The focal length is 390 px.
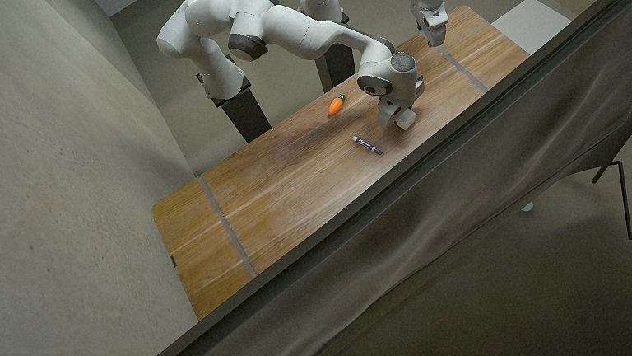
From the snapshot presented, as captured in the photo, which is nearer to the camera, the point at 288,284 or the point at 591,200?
the point at 288,284

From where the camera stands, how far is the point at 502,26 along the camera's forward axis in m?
2.17

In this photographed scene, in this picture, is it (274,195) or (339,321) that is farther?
(274,195)

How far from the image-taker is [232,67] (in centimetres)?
155.6

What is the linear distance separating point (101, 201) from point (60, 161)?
0.16m

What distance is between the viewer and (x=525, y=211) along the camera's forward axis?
2.02 meters

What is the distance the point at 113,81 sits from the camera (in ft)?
7.20

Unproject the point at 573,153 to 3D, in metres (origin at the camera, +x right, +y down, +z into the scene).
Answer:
(0.789, -0.074, 1.201)

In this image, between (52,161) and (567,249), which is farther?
(567,249)

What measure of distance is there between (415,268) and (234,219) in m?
0.64

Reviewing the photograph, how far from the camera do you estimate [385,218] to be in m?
0.56

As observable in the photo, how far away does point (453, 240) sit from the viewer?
1.17 metres

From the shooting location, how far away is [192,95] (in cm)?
284.5

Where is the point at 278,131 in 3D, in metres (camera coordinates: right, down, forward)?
(-0.144, -0.179, 1.508)

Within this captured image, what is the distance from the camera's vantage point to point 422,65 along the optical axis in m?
1.50

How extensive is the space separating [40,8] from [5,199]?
56.87 inches

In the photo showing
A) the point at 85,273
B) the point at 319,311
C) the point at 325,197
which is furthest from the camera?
the point at 325,197

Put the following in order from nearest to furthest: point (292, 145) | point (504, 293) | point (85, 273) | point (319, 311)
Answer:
1. point (319, 311)
2. point (85, 273)
3. point (292, 145)
4. point (504, 293)

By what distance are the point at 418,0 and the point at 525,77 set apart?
0.93 m

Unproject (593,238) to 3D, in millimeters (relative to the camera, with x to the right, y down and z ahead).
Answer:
(1370, 298, 1931)

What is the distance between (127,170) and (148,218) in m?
0.24

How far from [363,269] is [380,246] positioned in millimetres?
62

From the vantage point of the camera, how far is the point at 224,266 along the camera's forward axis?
1.33 meters
